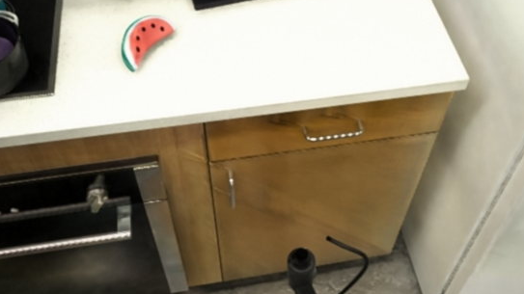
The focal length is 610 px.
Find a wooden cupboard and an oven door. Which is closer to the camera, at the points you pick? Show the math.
Wooden cupboard: pixel (358, 210), depth: about 141.4 cm
Oven door: pixel (92, 248), depth: about 125.7 cm
Comparison: 125.7 < 141.4
Answer: oven door
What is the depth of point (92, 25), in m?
1.10
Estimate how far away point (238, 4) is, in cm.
115.2
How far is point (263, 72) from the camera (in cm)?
104.6
